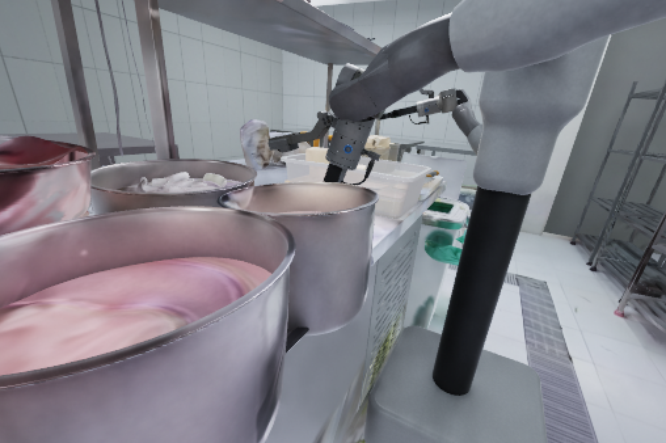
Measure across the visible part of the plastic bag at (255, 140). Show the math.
Real size ≈ 21.7 cm
Opposite edges: (251, 119), (261, 170)
Size in the image = √((261 − 251)² + (170 − 119)²) = 52 px
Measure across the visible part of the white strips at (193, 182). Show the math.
Real size ≈ 11.1 cm
Opposite edges: (152, 182), (226, 182)
Size in the image = 226 − 152 = 74 px
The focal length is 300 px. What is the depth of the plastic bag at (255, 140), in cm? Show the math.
Depth = focal length × real size / size in the image = 300 × 21.7 / 52 = 125.2 cm
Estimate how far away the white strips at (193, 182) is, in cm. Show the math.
Depth = focal length × real size / size in the image = 300 × 11.1 / 74 = 45.0 cm
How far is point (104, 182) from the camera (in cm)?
40.1
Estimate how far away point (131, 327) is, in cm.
18.8
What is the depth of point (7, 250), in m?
0.208
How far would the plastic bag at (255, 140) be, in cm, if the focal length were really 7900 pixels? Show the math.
Depth = focal length × real size / size in the image = 7900 × 21.7 / 52 = 3296.7 cm
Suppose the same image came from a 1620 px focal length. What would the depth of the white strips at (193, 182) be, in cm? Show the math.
Depth = focal length × real size / size in the image = 1620 × 11.1 / 74 = 243.0 cm
